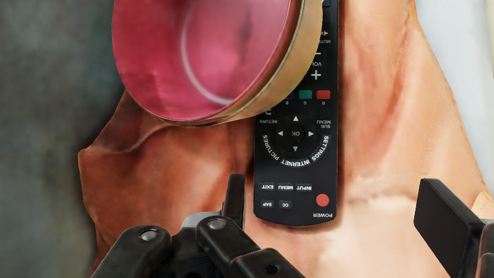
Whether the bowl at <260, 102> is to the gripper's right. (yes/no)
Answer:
No.
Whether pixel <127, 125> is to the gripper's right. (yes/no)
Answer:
No.
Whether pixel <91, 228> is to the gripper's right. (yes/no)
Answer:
No.
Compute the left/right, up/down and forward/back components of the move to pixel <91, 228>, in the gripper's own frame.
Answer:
Using the gripper's own axes, the move from the fingertips to pixel <91, 228> is 0.142 metres to the left, 0.069 metres down and 0.080 metres forward.
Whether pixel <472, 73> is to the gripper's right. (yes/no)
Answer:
Yes.
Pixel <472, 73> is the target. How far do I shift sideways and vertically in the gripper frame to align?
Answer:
It's 0.120 metres to the right and 0.029 metres up.
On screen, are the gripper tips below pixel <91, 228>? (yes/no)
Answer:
No.
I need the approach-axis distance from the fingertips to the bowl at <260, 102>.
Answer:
0.038 metres ahead.
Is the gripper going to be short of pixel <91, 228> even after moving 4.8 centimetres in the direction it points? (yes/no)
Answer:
Yes.
